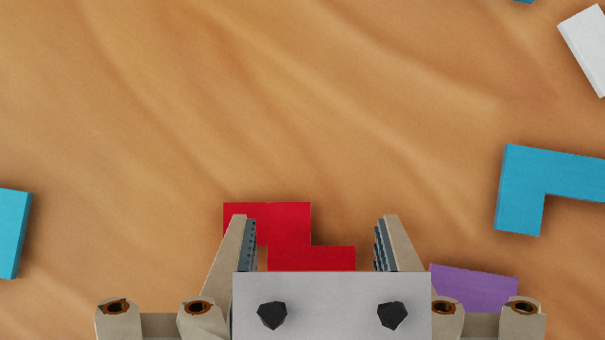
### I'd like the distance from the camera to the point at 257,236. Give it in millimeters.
The depth is 231 mm.

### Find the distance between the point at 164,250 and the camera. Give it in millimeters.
About 235 mm.

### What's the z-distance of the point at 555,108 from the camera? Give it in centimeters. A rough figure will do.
Its depth is about 24 cm.

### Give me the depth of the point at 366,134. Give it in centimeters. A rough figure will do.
Close to 24 cm.

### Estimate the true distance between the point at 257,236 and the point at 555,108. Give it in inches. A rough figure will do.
4 in

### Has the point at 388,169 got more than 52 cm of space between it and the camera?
no

